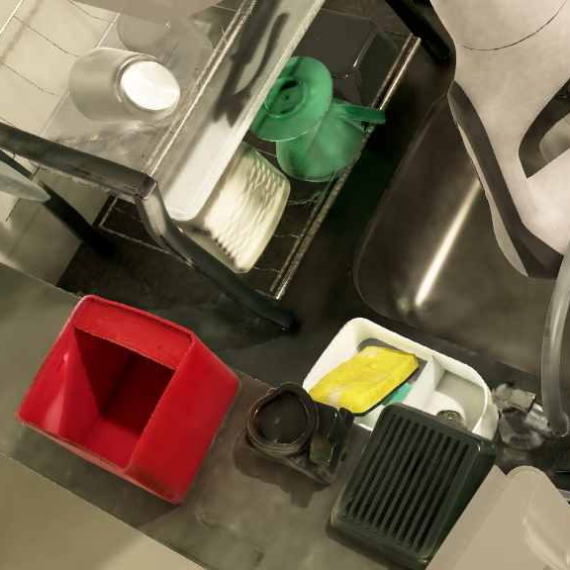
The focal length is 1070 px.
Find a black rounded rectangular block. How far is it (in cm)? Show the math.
Pixel: (468, 474)
Edge pixels: (380, 553), (445, 420)
Apparent span = sqrt((445 - 380)^2 + (553 - 420)^2) = 148 px
True span ≈ 10.4 cm
Depth = focal length * true span / apparent span = 1070 * 10.4 / 148 = 75.2 cm
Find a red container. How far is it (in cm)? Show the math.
Pixel: (99, 381)
Edge pixels: (50, 350), (215, 434)
Apparent span = sqrt((215 - 50)^2 + (434 - 350)^2) = 185 px
True span ≈ 14.2 cm
Depth = focal length * true span / apparent span = 1070 * 14.2 / 185 = 82.1 cm
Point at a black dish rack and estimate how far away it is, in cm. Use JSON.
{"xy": [114, 173], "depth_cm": 94.7}
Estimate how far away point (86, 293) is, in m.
1.338
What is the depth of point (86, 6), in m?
1.265
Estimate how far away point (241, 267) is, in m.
1.195
